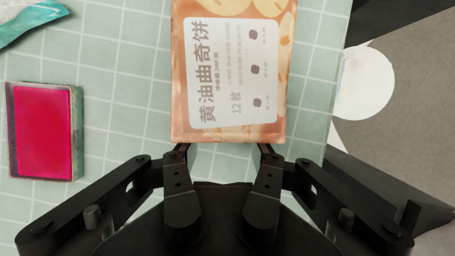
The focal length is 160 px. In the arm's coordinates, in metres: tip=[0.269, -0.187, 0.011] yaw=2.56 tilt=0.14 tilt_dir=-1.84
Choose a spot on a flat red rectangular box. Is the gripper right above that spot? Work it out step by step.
Flat red rectangular box: pixel (50, 145)
Going straight down, the gripper lands at: (227, 132)
Error right in the picture ≈ -0.218 m
Error up in the picture ≈ -0.020 m
Picture right, in the arm's axes = (cos(yaw), sin(yaw)) = (cos(2.56), sin(2.56)) = (-0.836, 0.549)
Picture up, in the arm's axes = (-sin(yaw), cos(yaw)) = (-0.549, -0.836)
Move = error right * picture right + error up * picture up = -0.218 * (-0.836, 0.549) + (-0.020) * (-0.549, -0.836) = (0.193, -0.103) m
New position = tip + move = (0.269, -0.187) + (0.193, -0.103) = (0.462, -0.290) m
Length of the move = sqrt(0.193^2 + (-0.103)^2) = 0.219 m
Lined up (within 0.02 m)? 0.219 >= 0.02, so no
